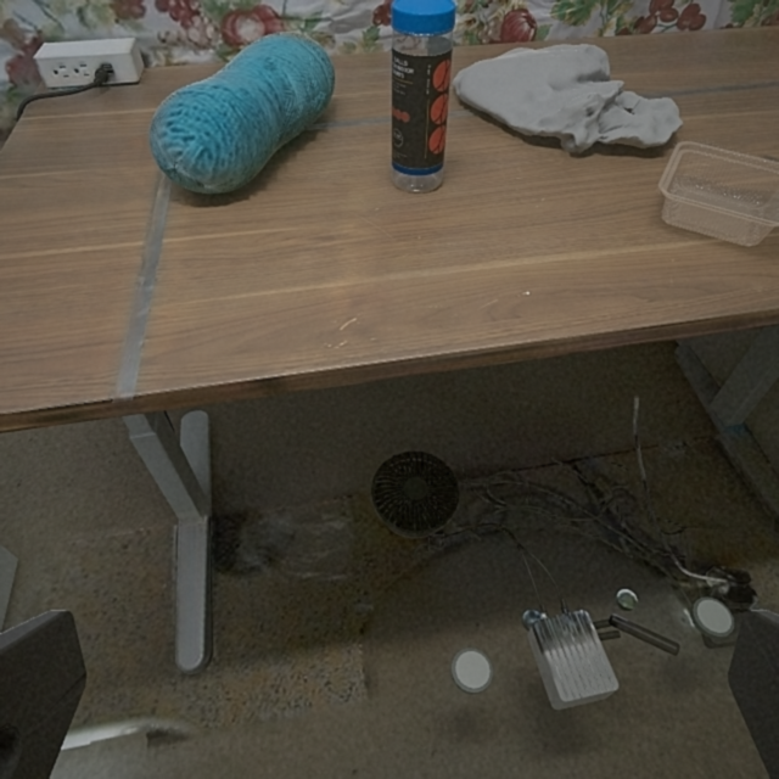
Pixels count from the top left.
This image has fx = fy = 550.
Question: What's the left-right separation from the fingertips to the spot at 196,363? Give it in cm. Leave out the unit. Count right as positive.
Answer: -17.0

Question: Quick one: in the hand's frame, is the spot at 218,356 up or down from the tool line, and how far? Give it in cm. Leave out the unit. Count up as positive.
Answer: -6.9

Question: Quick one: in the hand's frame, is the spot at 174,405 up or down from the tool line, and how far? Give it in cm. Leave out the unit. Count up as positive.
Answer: -10.6

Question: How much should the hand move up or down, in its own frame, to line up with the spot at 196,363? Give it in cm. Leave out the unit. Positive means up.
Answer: -7.3

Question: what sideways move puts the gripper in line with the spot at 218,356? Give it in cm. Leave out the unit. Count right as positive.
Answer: -15.2

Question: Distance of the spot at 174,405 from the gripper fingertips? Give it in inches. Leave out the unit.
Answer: 17.0

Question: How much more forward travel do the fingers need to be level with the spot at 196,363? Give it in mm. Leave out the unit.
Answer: 393

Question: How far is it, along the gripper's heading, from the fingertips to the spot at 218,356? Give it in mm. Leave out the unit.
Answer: 400

